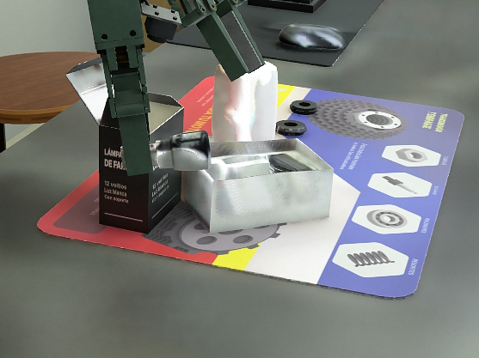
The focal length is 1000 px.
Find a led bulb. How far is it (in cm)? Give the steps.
Location: (188, 154)
Opposite edges: (178, 134), (182, 170)
Size in pixels = √((182 − 178)² + (170 − 134)²) = 36 px
Actual size ≈ 3.4 cm
Distance = focal length × actual size ÷ size in pixels = 1000 × 3.4 ÷ 36 = 94.4 cm
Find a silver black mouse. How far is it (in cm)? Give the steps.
Location: (317, 36)
Opposite edges: (278, 34), (347, 38)
Size in pixels = √((347 − 278)² + (38 − 34)²) = 69 px
Actual size ≈ 12.0 cm
Distance = focal length × actual size ÷ size in pixels = 1000 × 12.0 ÷ 69 = 173.9 cm
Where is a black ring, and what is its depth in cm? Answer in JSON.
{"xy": [288, 128], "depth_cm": 130.7}
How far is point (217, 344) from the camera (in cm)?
84.3
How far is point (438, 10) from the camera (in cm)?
206.0
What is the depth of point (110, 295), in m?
0.905
